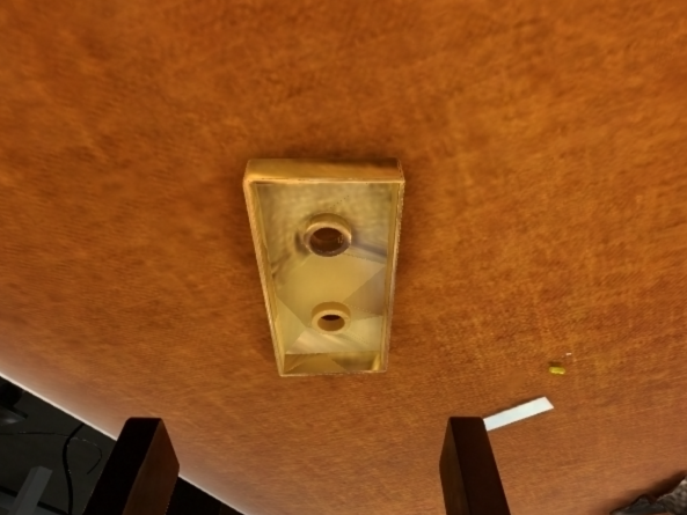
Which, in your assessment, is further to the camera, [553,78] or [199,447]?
[199,447]

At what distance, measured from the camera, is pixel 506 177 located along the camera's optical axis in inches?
4.79

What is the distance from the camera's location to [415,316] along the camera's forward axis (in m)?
0.165

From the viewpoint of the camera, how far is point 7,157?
112mm

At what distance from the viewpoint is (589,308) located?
16.6cm

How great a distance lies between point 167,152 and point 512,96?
8.7 centimetres

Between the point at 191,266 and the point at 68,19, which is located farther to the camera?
the point at 191,266

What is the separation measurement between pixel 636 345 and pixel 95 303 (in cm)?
20.7

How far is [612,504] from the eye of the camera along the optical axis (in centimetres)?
31.5

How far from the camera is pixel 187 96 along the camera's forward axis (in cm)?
10.1

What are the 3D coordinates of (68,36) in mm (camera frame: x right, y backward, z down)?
(-58, -91, -47)

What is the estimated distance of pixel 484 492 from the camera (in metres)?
0.085

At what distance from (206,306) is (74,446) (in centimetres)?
145.1

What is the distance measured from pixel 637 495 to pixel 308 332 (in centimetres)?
28.3

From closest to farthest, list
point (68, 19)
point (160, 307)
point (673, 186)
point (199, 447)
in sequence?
point (68, 19)
point (673, 186)
point (160, 307)
point (199, 447)

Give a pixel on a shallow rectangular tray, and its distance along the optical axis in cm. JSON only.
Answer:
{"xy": [353, 206], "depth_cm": 12.4}

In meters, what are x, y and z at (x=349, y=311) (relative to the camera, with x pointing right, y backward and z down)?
(0.002, -0.154, 0.018)

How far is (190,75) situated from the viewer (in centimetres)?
9.8
